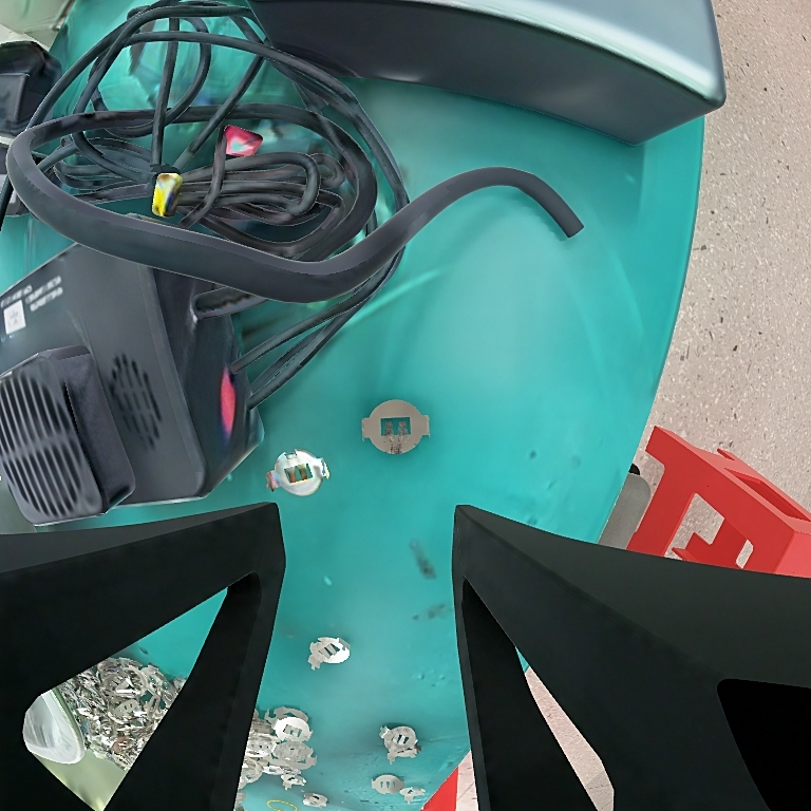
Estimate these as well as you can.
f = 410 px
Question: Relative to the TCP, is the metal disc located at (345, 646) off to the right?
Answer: No

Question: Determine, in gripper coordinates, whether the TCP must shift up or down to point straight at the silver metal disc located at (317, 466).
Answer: Down

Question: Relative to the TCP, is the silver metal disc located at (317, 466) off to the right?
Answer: No

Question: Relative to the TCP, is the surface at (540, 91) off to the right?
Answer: Yes

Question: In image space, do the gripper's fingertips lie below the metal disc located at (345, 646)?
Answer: No

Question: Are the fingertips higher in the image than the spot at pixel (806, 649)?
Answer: Yes

